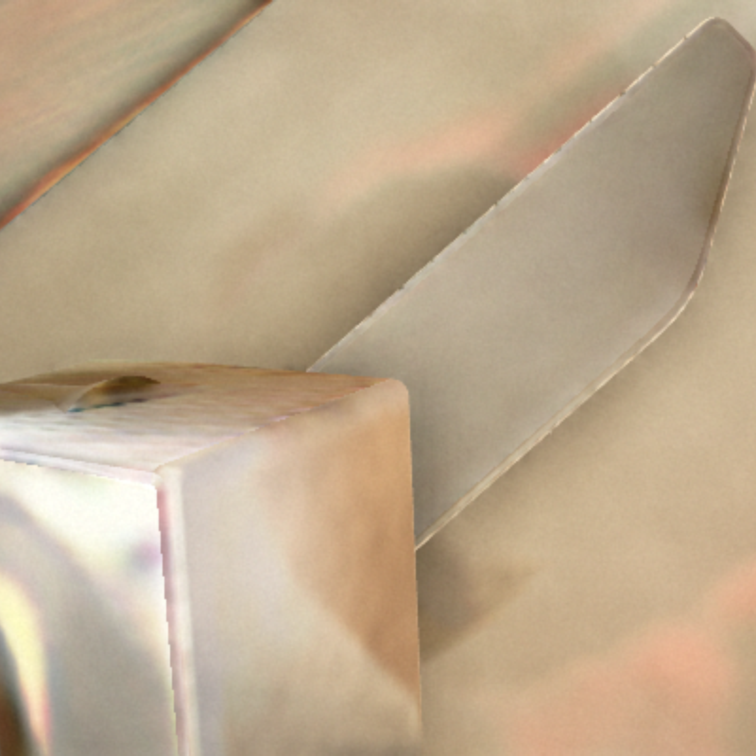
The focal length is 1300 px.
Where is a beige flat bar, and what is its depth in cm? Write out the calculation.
Pixel: (535, 267)
Opposite edges: (498, 202), (634, 356)
Size in the image = sqrt((634 - 498)**2 + (356 - 202)**2) = 205 px
Actual size ~ 1.8 cm
Depth = focal length * actual size / size in the image = 1300 * 1.8 / 205 = 11.4 cm
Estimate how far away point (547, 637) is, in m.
0.14
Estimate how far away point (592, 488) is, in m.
0.14
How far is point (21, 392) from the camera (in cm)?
9.9
